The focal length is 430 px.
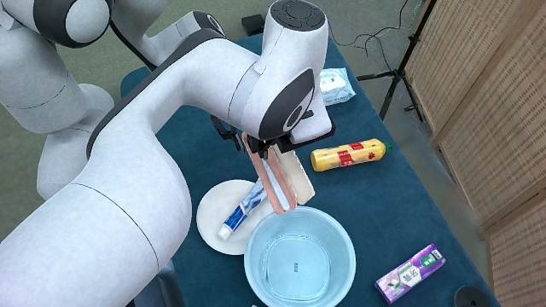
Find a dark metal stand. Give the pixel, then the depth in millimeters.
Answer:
[415,36], 1779 millimeters

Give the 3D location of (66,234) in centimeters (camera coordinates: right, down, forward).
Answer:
(-15.0, 5.9, 31.1)

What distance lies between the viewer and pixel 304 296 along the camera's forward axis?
103.4 cm

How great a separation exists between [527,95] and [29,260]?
1.625 metres

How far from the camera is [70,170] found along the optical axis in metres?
0.753

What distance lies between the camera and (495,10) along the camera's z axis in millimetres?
1570

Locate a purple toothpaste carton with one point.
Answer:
(415,268)

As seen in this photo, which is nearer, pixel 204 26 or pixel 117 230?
pixel 117 230

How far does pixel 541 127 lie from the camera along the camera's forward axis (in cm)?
146.1

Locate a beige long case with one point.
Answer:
[302, 188]

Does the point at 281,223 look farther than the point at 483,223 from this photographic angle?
No

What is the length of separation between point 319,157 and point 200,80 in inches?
26.77

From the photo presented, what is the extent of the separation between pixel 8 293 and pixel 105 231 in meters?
0.071

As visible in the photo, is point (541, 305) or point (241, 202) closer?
point (241, 202)

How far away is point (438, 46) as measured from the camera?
1.968 meters

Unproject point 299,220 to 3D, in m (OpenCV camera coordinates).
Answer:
(0.066, 0.169, 1.079)

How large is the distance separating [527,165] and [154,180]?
157.7cm

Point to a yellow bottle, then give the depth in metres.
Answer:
[339, 159], 1.169 metres

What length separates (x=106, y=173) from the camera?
1.167 feet

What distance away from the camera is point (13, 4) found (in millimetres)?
546

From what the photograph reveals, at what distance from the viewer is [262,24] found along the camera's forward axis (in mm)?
2458
